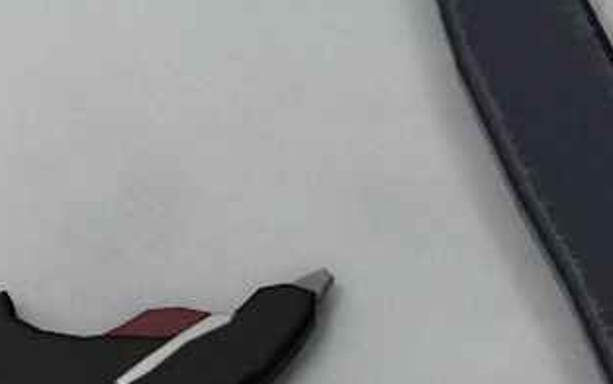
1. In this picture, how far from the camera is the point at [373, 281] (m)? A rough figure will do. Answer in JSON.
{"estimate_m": 1.4}
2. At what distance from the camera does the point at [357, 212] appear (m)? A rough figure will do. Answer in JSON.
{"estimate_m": 1.4}
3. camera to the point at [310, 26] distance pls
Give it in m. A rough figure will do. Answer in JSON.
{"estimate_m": 1.4}
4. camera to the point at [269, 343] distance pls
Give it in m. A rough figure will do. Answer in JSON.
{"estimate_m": 1.3}
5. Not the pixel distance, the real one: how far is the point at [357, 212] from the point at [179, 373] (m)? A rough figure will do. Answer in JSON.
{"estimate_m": 0.1}
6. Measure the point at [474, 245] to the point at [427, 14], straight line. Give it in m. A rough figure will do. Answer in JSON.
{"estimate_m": 0.1}
